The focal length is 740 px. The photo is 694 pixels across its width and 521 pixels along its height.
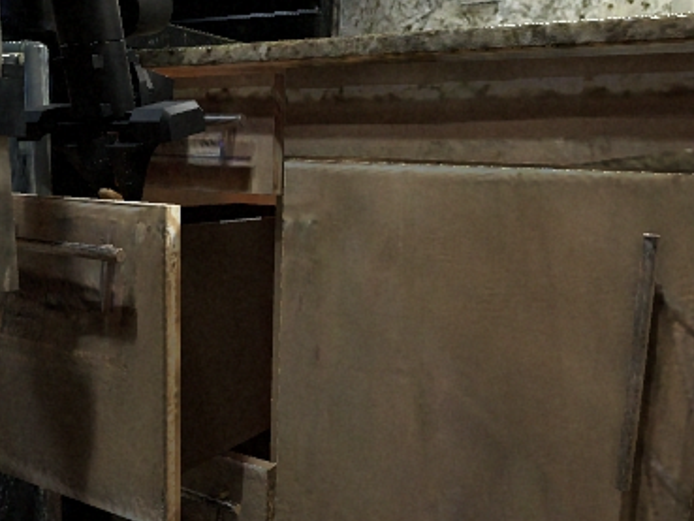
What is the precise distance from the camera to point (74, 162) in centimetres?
67.9

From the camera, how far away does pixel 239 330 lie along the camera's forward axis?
769 millimetres

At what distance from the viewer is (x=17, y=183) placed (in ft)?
2.63

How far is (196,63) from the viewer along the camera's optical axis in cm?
75.1

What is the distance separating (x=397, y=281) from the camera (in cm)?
70.2

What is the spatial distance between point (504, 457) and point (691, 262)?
0.23 m

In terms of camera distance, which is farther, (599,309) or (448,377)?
(448,377)

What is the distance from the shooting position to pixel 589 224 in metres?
0.61

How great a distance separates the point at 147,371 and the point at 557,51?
1.408 feet

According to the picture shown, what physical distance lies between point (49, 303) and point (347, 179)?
0.31 m

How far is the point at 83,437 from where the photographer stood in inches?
26.72

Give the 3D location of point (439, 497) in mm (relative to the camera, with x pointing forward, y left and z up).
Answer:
(702, -88, -226)

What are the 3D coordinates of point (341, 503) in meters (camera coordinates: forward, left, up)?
(0.757, 0.006, -0.252)

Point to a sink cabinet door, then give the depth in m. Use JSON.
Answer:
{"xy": [435, 388], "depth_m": 0.694}

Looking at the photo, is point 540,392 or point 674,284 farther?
point 540,392

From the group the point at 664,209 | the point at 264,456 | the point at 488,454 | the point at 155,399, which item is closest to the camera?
the point at 664,209

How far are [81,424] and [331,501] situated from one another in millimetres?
268

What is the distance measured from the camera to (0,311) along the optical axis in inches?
28.18
